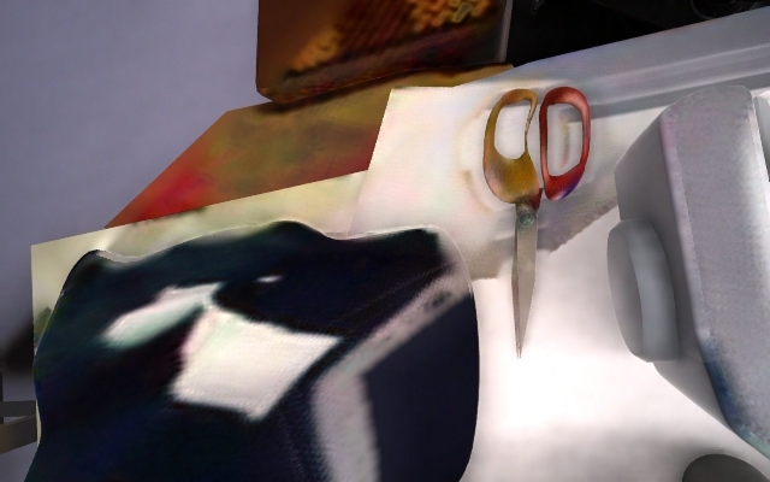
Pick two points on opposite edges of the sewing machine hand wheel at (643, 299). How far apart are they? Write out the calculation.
Physical span ≈ 7.7 cm
Edge pixels: (630, 219), (653, 362)
Span in pixels = √((653 − 630)² + (362 − 219)²) = 145 px
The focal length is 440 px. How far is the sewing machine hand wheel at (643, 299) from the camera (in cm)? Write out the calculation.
Depth = focal length × physical span / span in pixels = 440 × 7.7 / 145 = 23.4 cm
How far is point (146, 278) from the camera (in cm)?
55.0
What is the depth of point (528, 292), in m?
0.42
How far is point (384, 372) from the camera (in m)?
0.39
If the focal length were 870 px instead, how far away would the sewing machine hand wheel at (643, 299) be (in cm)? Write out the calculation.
Depth = focal length × physical span / span in pixels = 870 × 7.7 / 145 = 46.2 cm
